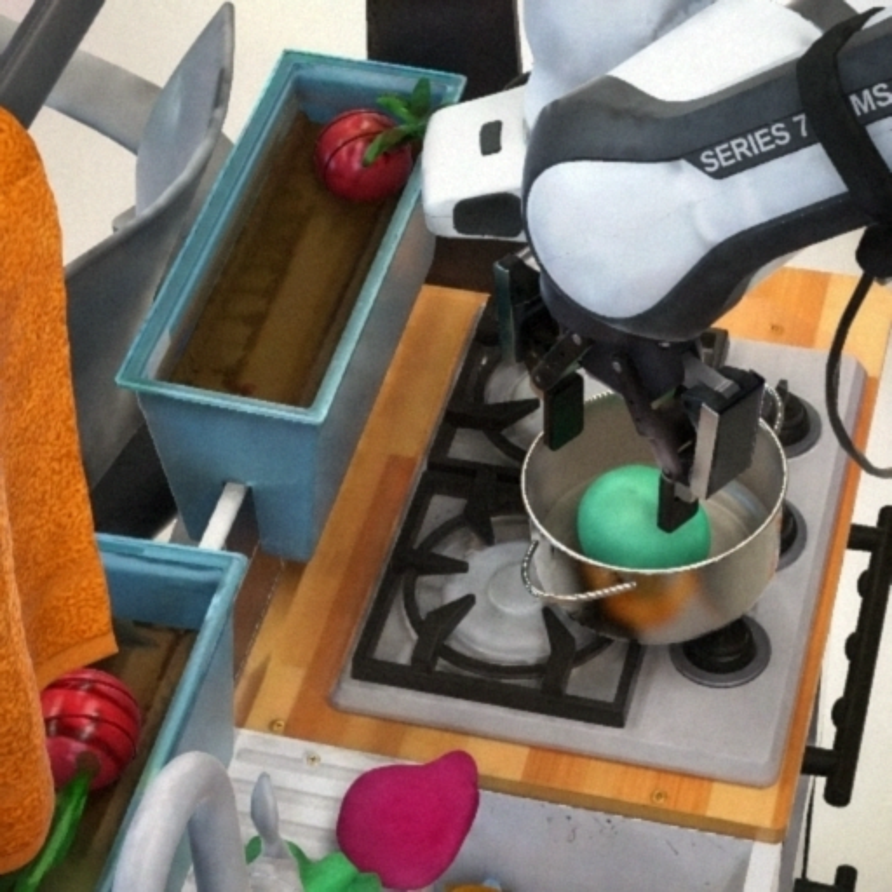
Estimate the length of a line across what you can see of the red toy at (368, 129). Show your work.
Actual size ≈ 4.2 cm
Opposite edges: (343, 113), (412, 157)
Apparent size = √((412 − 343)² + (157 − 113)²) = 82 px
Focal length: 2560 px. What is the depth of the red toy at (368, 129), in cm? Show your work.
Depth = focal length × actual size ÷ apparent size = 2560 × 4.2 ÷ 82 = 131.1 cm
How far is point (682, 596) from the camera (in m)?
1.202
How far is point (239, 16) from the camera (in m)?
2.653
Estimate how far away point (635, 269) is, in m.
0.904
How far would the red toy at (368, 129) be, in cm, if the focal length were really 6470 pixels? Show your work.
Depth = focal length × actual size ÷ apparent size = 6470 × 4.2 ÷ 82 = 331.4 cm
